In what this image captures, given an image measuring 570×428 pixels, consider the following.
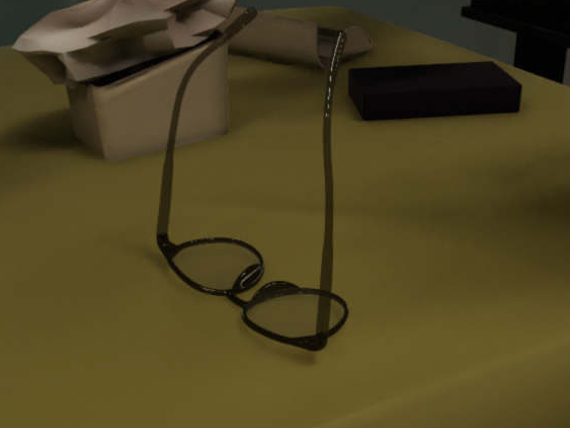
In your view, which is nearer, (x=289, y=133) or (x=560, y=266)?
(x=560, y=266)

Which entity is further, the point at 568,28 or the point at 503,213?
the point at 568,28

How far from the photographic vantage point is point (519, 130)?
0.684m

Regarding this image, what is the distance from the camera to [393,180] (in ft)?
1.961

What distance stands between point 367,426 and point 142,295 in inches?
6.19

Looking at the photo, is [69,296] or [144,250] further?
[144,250]

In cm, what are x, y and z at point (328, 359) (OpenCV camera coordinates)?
(2.2, 7.2, 40.3)

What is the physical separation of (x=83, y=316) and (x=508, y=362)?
0.224 meters

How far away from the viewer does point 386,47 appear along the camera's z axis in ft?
3.066

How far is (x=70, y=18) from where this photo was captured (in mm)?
630

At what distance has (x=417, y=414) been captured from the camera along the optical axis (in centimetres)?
38.0

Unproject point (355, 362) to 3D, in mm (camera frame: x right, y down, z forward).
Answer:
(35, 73, 401)

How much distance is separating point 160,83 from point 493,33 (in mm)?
1273

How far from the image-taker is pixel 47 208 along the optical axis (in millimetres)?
566

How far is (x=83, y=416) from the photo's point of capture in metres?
0.368

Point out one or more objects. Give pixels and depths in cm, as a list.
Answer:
- thin dark framed eyeglasses (311, 309): 43.5 cm
- dark box (427, 85): 71.2 cm

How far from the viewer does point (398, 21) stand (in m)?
1.632

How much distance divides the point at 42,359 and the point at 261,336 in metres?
0.112
